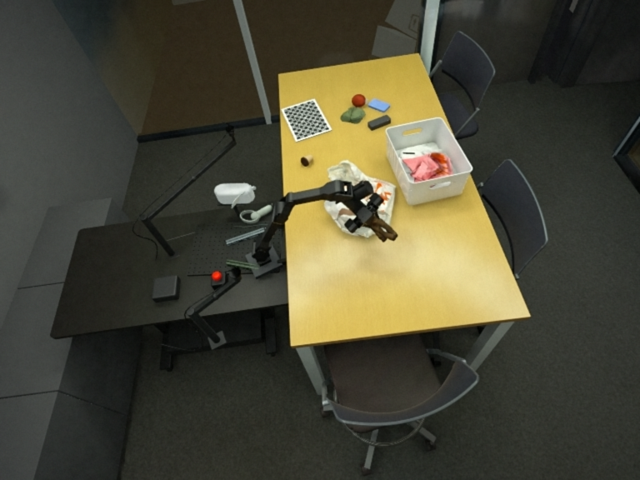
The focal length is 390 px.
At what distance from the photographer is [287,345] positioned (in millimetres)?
2546

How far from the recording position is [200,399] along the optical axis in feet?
7.91

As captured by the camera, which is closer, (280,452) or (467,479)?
(467,479)

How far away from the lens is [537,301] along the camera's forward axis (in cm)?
253.3

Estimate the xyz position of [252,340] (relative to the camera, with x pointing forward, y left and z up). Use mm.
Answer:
(2395, 414, -620)

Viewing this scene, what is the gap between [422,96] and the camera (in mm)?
2258

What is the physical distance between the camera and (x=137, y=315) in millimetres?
1794

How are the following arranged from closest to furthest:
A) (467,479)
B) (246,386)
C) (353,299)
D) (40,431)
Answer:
(353,299) < (40,431) < (467,479) < (246,386)

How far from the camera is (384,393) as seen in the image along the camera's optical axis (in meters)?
1.58

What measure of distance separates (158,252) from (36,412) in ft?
2.92

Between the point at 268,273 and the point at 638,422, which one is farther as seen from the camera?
the point at 638,422

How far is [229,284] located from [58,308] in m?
1.01

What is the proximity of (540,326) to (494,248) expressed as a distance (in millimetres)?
1145

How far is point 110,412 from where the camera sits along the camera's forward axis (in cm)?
218.1

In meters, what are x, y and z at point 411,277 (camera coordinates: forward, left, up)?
(1.607, -0.378, -0.157)

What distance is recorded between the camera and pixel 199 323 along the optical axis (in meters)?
1.49

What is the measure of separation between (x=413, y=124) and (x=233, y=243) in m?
1.07

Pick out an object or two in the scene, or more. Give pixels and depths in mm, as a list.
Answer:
- white basket (442, 139): 1921 mm
- brown stuffed toy (375, 227): 1571 mm
- chair (392, 390): 1581 mm
